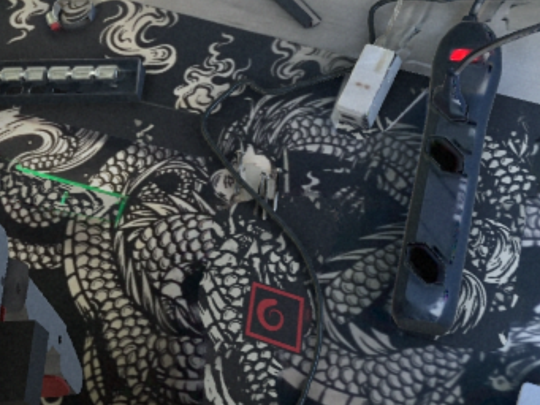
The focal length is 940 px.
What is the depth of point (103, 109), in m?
0.765
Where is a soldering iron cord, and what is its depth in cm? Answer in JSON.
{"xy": [212, 144], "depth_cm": 73.2}
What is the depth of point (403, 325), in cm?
65.2
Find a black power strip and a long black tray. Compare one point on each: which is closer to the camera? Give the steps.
Black power strip: pixel (425, 246), depth ≈ 64.9 cm
Long black tray: pixel (102, 73), depth ≈ 77.1 cm
Compare the depths: 64.9 < 77.1
Closer: black power strip
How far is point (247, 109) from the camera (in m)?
0.760
